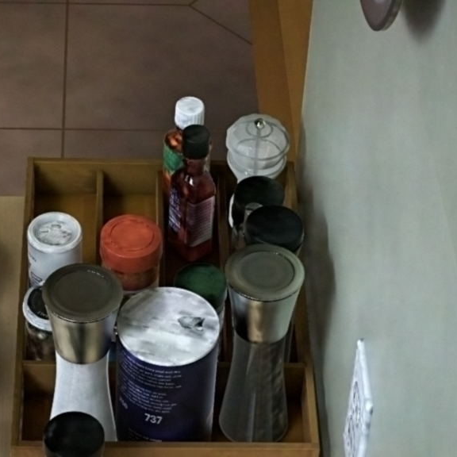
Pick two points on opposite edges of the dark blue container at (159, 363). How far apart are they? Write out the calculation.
Real size ~ 8.4 cm
Opposite edges: (116, 363), (216, 365)
Apparent size = sqrt((216 - 116)**2 + (365 - 363)**2) = 100 px
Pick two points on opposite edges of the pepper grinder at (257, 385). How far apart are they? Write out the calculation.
Real size ~ 5.1 cm
Opposite edges: (226, 385), (284, 385)
Apparent size = 284 - 226 = 58 px
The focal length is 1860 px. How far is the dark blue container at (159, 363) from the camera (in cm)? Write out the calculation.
Depth = focal length * real size / apparent size = 1860 * 8.4 / 100 = 156.2 cm
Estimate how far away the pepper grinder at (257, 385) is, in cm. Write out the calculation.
Depth = focal length * real size / apparent size = 1860 * 5.1 / 58 = 163.6 cm
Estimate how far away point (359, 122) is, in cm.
142.5
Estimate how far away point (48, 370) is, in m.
1.646
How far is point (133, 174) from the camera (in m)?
1.838
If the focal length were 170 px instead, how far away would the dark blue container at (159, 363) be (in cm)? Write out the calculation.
Depth = focal length * real size / apparent size = 170 * 8.4 / 100 = 14.3 cm
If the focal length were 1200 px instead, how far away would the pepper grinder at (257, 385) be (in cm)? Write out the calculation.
Depth = focal length * real size / apparent size = 1200 * 5.1 / 58 = 105.5 cm
